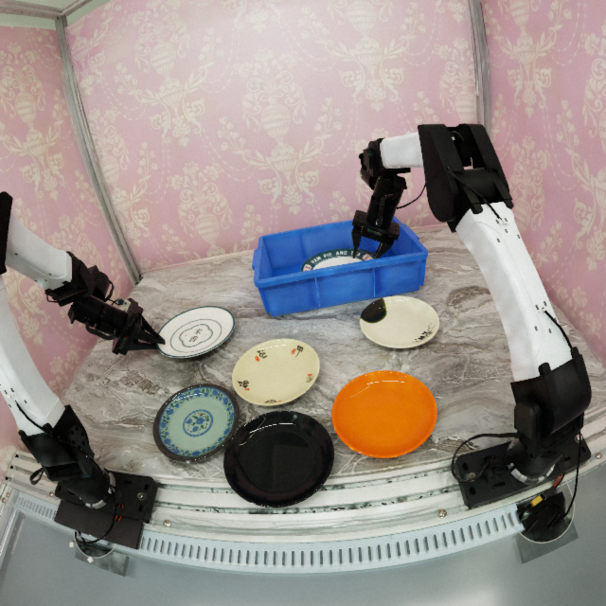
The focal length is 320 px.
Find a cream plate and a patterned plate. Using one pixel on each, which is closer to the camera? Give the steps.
Cream plate: at (401, 314), depth ≈ 59.9 cm
Patterned plate: at (180, 418), depth ≈ 47.2 cm
Comparison: 47.2 < 59.9
Closer to the camera: patterned plate
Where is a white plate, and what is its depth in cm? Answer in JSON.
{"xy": [193, 324], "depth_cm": 68.3}
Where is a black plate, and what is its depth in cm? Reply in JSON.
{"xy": [286, 475], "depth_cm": 37.2}
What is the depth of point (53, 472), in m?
0.299
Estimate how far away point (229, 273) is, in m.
0.878
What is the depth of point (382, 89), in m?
0.701
